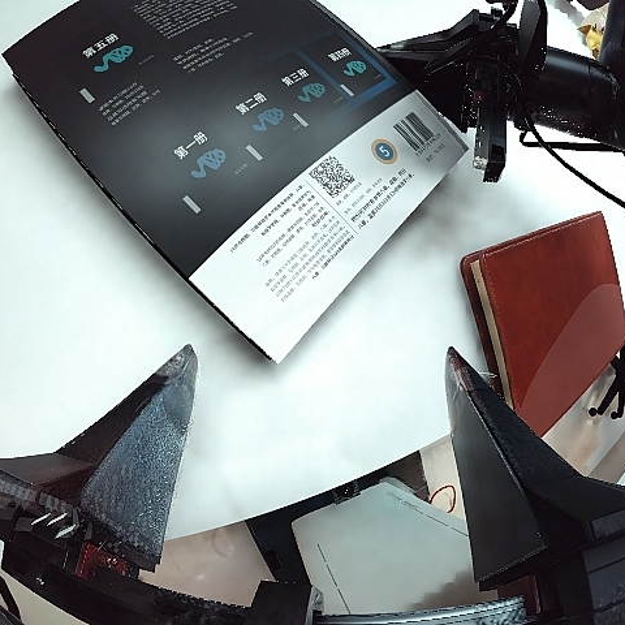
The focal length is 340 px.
What's the depth of the red book at (556, 332) in this frame?
Answer:
225 millimetres, roughly.
how far ahead along the gripper direction is the black book at (309, 126)
Answer:
Around 95 millimetres forward.
Would a 10 millimetres advance of the TCP along its approach vector fall short of the surface at (276, 382)?
Answer:
Yes
In 3D, how far are the fingertips from the surface at (382, 422)?
Answer:
Distance is 88 millimetres.
left or right of the jaws: the red book at (556, 332)
Answer:
Right.
